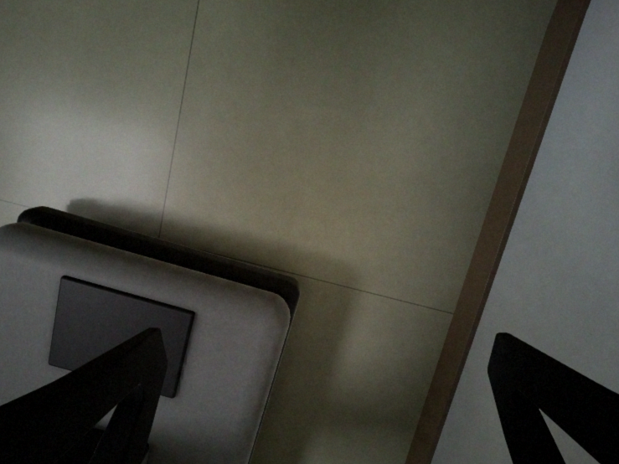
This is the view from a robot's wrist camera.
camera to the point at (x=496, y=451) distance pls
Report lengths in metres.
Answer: 0.565
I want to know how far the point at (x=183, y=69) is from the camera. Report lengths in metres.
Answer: 0.716
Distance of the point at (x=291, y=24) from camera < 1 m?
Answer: Yes.
